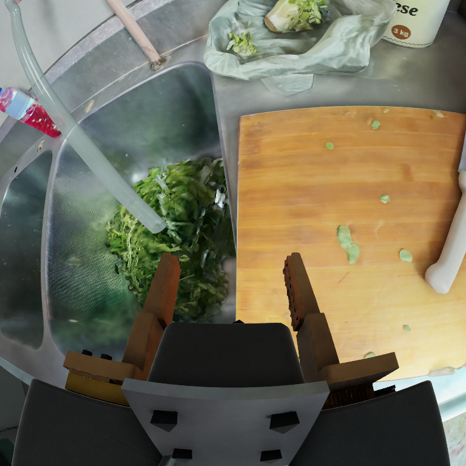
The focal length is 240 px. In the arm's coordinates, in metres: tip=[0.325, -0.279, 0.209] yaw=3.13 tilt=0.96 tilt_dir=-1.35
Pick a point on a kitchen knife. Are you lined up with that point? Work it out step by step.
Kitchen knife: pixel (447, 266)
Where the gripper would land if lowered straight down: (269, 270)
Offset right in the image ≈ 0.171 m
Offset up in the image ≈ -0.008 m
Image right, in the arm's axes = (cos(yaw), sin(yaw)) = (cos(3.13), sin(3.13)) = (-1.000, 0.012)
Image up, in the arm's axes = (-sin(yaw), cos(yaw)) = (-0.012, -1.000)
Move = offset right × image right + offset up × image up = 0.171 × (-1.000, 0.012) + (-0.008) × (-0.012, -1.000) = (-0.171, 0.010) m
Goal = tip + move = (0.325, -0.279) + (-0.171, 0.010) = (0.154, -0.269) m
Length of the move = √((-0.171)² + 0.010²) = 0.171 m
Lined up (within 0.02 m)? 0.171 ≥ 0.02, so no
